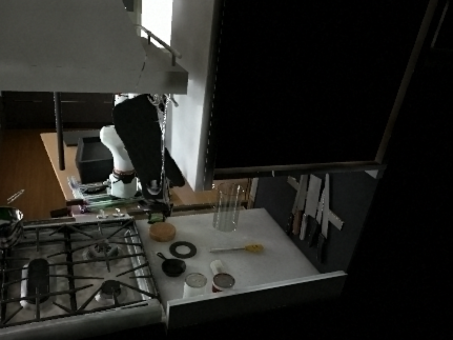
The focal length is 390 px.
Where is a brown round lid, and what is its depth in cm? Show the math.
Position in the image: (169, 231)
Endpoints: (149, 232), (175, 232)
Span in pixels = 175 − 149 = 26 px
Actual span ≈ 10.9 cm
Depth = focal length × actual span ÷ span in pixels = 390 × 10.9 ÷ 26 = 163.5 cm
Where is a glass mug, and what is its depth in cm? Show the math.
Position in the image: (227, 210)
Endpoints: (218, 230), (227, 182)
Span in pixels = √((227 − 218)² + (230 − 182)²) = 49 px
Actual span ≈ 22.3 cm
Depth = focal length × actual span ÷ span in pixels = 390 × 22.3 ÷ 49 = 177.5 cm
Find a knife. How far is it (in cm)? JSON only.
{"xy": [292, 213], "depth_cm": 175.0}
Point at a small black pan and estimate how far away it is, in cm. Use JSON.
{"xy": [179, 268], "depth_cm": 152.8}
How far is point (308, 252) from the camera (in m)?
1.683
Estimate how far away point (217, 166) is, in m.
1.059
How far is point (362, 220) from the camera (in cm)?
136.2
